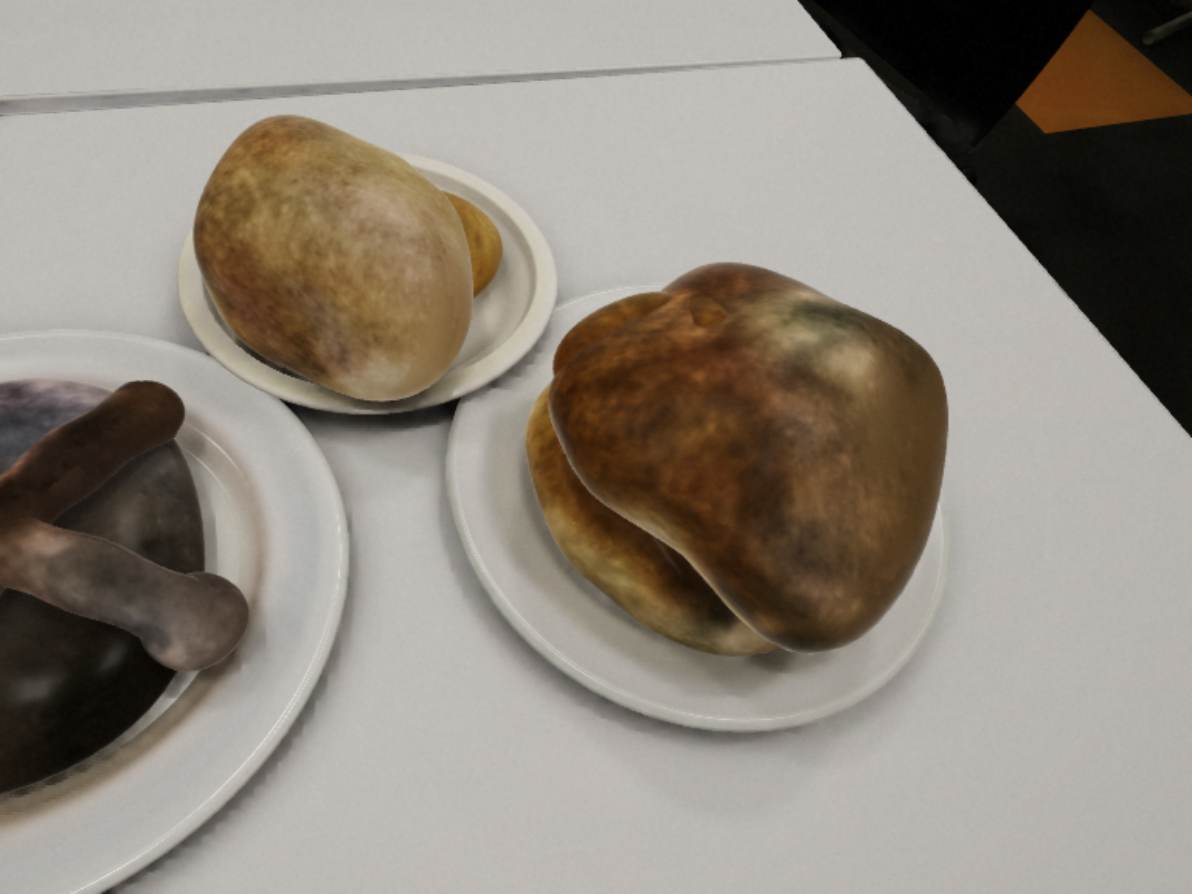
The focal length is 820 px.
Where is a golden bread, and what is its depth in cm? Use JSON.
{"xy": [340, 239], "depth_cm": 25.6}
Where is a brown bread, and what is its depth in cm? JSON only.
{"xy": [818, 430], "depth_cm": 21.6}
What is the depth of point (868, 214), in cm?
43.1
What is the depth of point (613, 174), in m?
0.412
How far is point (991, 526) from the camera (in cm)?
33.0
